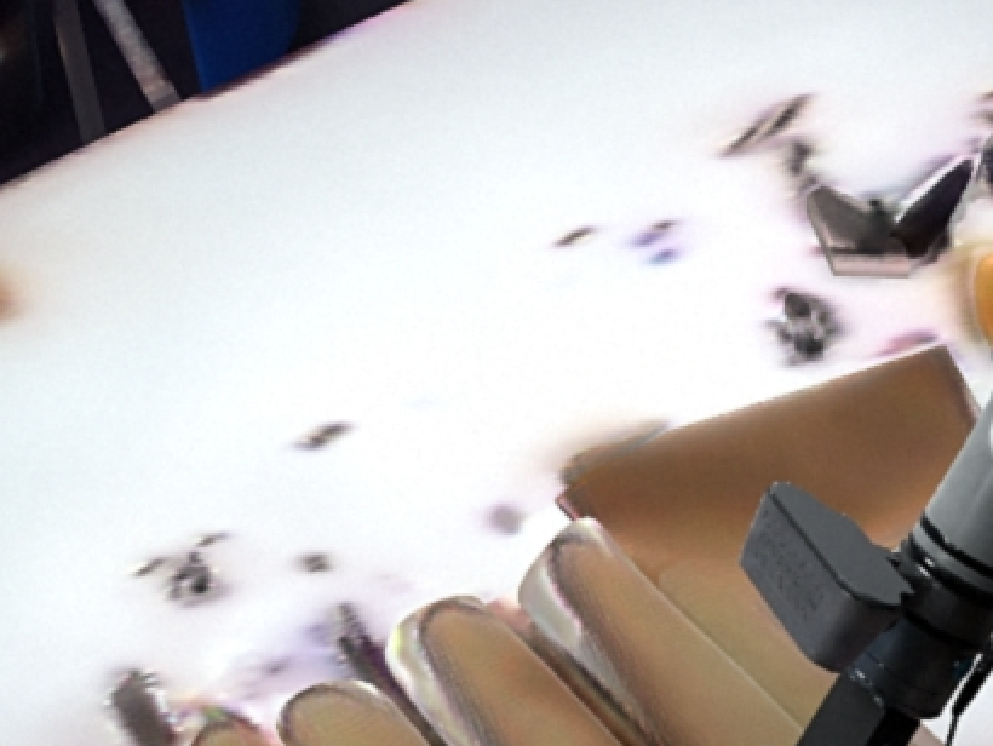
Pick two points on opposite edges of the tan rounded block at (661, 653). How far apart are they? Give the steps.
True span ≈ 7.6 cm
Endpoints: (605, 704), (692, 625)
Span in pixels = sqrt((692 - 605)^2 + (704 - 625)^2) = 118 px
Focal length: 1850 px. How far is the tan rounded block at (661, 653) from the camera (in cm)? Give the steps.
Depth = focal length * true span / span in pixels = 1850 * 7.6 / 118 = 119.2 cm
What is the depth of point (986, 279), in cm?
157.6
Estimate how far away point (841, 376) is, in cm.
146.4
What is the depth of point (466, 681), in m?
1.187
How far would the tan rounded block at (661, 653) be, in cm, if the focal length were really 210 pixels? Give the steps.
Depth = focal length * true span / span in pixels = 210 * 7.6 / 118 = 13.5 cm
